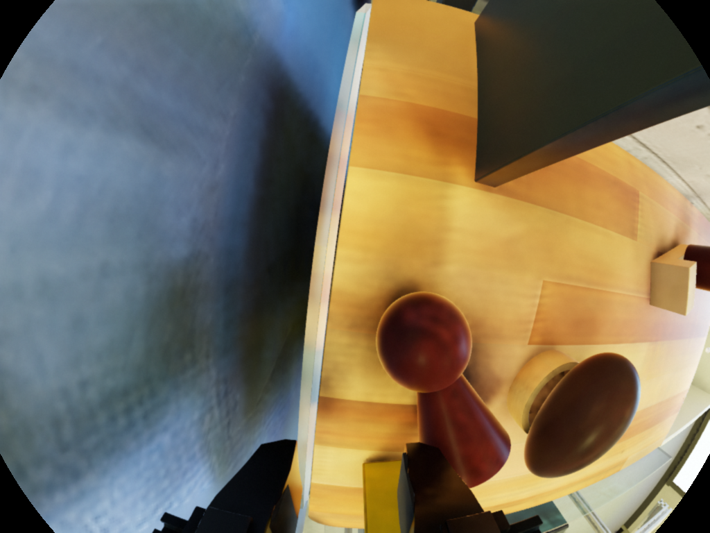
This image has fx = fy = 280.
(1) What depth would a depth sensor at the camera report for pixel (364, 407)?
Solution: 10.5 cm.
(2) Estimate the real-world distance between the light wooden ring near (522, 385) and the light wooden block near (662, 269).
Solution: 11.8 cm.
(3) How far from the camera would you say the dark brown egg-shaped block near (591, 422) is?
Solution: 5.9 cm.
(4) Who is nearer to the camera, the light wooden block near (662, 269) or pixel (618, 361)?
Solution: Pixel (618, 361).
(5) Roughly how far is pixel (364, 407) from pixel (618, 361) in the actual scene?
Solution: 10.4 cm.
